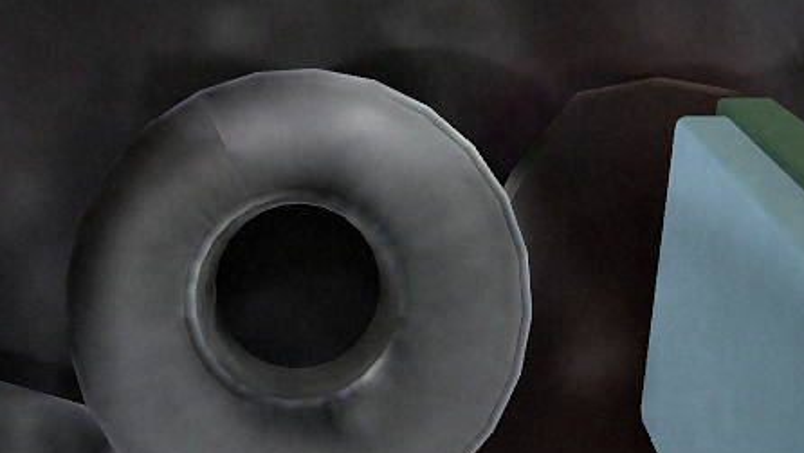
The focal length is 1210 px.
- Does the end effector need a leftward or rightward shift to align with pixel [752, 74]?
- right
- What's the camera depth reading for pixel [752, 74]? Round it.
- 0.11 meters
